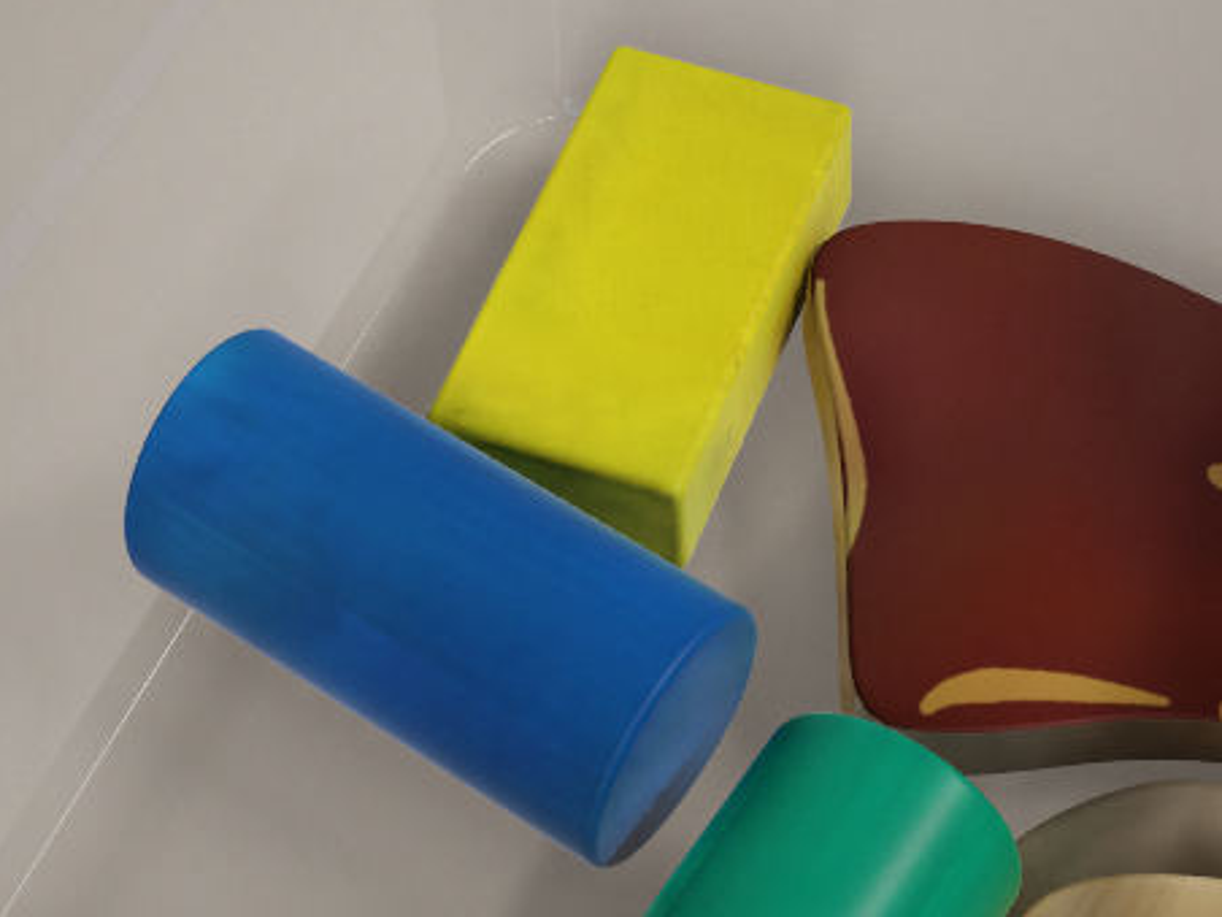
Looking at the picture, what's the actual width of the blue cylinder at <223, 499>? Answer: 29 mm
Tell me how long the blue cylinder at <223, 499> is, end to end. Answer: 65 mm
